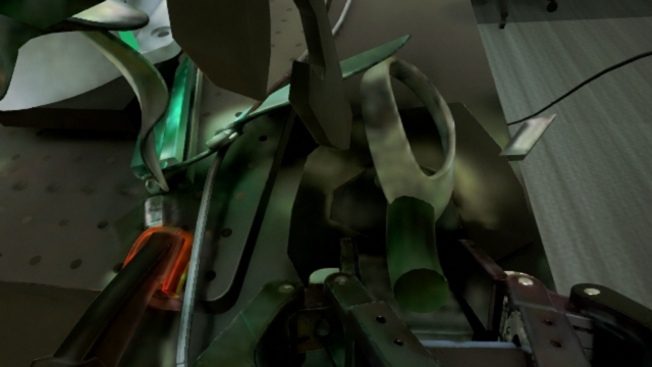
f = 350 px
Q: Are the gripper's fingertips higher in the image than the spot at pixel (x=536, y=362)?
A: Yes
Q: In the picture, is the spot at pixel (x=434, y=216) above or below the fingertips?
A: Above
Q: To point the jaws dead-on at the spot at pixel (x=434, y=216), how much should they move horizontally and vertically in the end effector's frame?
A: Right by 19 millimeters, then up by 15 millimeters
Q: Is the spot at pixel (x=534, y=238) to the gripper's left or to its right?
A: Right
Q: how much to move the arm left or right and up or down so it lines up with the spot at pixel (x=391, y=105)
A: Left by 1 millimeter and up by 70 millimeters
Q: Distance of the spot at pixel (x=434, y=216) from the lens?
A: 180 millimeters
